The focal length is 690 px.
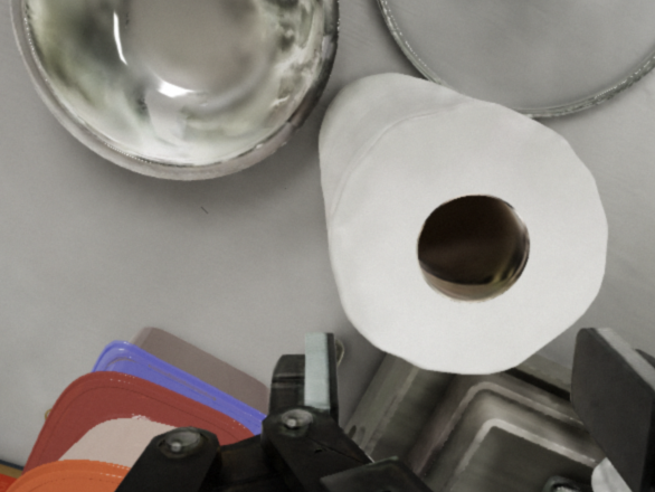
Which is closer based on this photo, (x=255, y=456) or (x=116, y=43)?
(x=255, y=456)

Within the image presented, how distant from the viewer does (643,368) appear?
0.443 feet

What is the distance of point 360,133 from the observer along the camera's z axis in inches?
11.45

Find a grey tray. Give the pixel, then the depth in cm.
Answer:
[474,382], 48.9 cm

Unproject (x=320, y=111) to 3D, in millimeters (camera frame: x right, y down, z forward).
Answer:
(-5, -100, 515)

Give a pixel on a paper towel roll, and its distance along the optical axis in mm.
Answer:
[510,227], 278 mm

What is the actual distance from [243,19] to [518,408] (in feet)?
1.124

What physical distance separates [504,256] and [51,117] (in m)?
0.375

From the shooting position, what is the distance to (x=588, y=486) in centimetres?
51.5

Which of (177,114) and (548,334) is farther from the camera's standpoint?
(177,114)

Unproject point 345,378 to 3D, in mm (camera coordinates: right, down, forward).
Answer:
(16, 112, 578)

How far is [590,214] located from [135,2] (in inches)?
14.49

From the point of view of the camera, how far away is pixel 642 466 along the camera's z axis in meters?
0.128

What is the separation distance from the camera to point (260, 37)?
498 mm

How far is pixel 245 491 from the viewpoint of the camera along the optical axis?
10.8 centimetres

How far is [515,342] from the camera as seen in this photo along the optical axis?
266mm

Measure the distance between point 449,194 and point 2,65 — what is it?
39.2cm

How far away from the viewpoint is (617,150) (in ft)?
1.734

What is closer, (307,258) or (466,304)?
(466,304)
